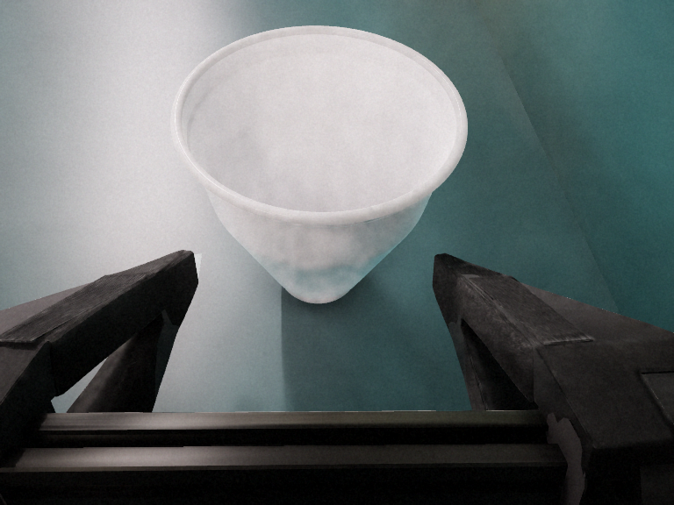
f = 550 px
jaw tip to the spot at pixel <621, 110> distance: 208 millimetres.
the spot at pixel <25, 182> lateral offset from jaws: Left by 125 millimetres.
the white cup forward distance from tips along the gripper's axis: 53 millimetres.
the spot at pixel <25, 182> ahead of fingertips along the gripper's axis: 84 millimetres.
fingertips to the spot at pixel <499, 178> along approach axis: 90 millimetres.
